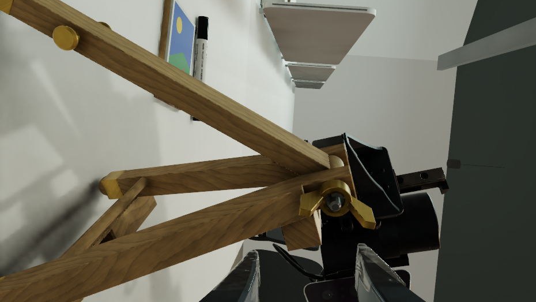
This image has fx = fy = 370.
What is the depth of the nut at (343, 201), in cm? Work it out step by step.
Actual span ≈ 3.2 cm
Endpoints: (303, 194), (370, 207)
Span in the image = √((370 − 303)² + (207 − 194)²) = 68 px
Depth = focal length × actual span ÷ span in the image = 370 × 3.2 ÷ 68 = 17.4 cm
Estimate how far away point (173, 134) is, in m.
0.45
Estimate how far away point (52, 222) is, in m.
0.24
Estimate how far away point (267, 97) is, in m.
1.50
